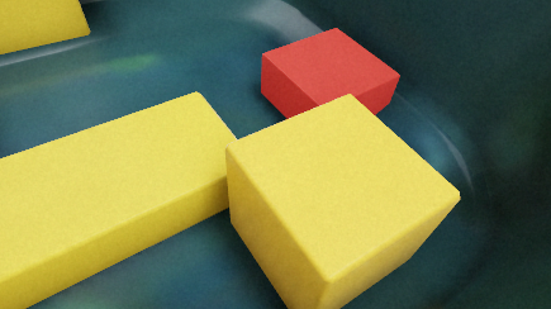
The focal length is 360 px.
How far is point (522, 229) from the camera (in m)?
0.07
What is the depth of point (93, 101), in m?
0.10
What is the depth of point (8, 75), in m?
0.10
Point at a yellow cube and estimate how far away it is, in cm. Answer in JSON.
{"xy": [336, 227], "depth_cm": 5.3}
